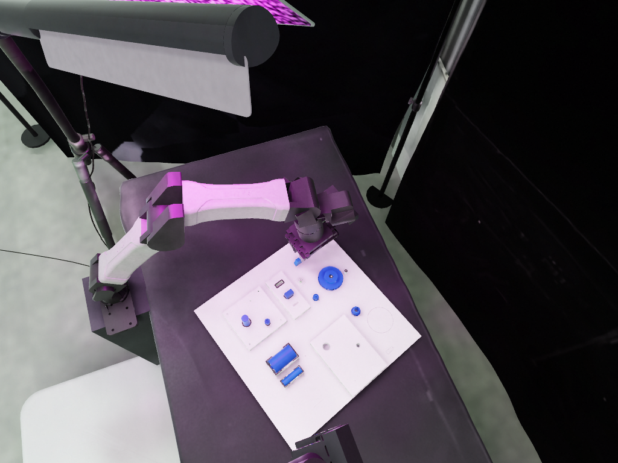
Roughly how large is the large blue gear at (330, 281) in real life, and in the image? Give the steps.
True size: about 6.4 cm
Endpoints: (330, 266), (330, 291)
Size in pixels = 291 - 266 = 25 px
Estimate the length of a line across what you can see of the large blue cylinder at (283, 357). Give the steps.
True size: about 6.0 cm
Endpoints: (271, 367), (293, 350)
Size in pixels = sqrt((293 - 271)^2 + (367 - 350)^2) = 28 px
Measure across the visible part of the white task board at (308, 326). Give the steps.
True size: about 38.2 cm
Endpoints: (262, 261), (357, 394)
Size in pixels = sqrt((357 - 262)^2 + (394 - 261)^2) = 163 px
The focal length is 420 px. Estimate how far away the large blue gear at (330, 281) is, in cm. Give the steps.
Distance from the camera = focal length * true size / size in pixels = 420 * 6.4 / 25 = 107.5 cm
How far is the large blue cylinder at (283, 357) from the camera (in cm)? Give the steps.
Distance from the camera = focal length * true size / size in pixels = 420 * 6.0 / 28 = 90.0 cm
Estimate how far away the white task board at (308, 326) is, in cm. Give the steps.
Distance from the camera = focal length * true size / size in pixels = 420 * 38.2 / 163 = 98.4 cm
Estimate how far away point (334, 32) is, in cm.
136.9
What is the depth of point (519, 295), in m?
1.35
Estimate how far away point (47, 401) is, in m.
1.37
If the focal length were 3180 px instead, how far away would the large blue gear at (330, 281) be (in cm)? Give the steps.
Distance from the camera = focal length * true size / size in pixels = 3180 * 6.4 / 25 = 814.1 cm
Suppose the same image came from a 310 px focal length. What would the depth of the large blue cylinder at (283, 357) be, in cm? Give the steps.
Distance from the camera = focal length * true size / size in pixels = 310 * 6.0 / 28 = 66.4 cm
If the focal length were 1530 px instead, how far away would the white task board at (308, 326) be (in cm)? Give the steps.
Distance from the camera = focal length * true size / size in pixels = 1530 * 38.2 / 163 = 358.6 cm
